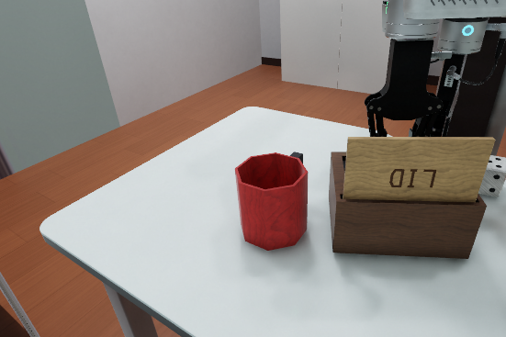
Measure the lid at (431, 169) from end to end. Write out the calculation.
True size ~ 15.0 cm
Endpoints: (345, 169), (485, 169)
Size in the image = 485 - 345 = 140 px
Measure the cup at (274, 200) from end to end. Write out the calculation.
True size ~ 13.4 cm
Endpoints: (269, 153), (279, 248)
Size in the image = sqrt((279 - 269)**2 + (248 - 153)**2) = 96 px
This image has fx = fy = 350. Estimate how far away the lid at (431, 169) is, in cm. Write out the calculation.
Distance from the camera = focal length * true size / size in the image = 350 * 15.0 / 140 = 37.5 cm
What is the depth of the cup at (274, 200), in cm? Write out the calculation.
Distance from the camera = focal length * true size / size in the image = 350 * 13.4 / 96 = 48.9 cm
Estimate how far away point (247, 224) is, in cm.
47.2
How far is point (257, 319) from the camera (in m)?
0.386
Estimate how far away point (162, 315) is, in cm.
40.0
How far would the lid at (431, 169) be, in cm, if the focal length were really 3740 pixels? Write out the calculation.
Distance from the camera = focal length * true size / size in the image = 3740 * 15.0 / 140 = 400.7 cm
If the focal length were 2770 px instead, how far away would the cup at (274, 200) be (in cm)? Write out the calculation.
Distance from the camera = focal length * true size / size in the image = 2770 * 13.4 / 96 = 386.6 cm
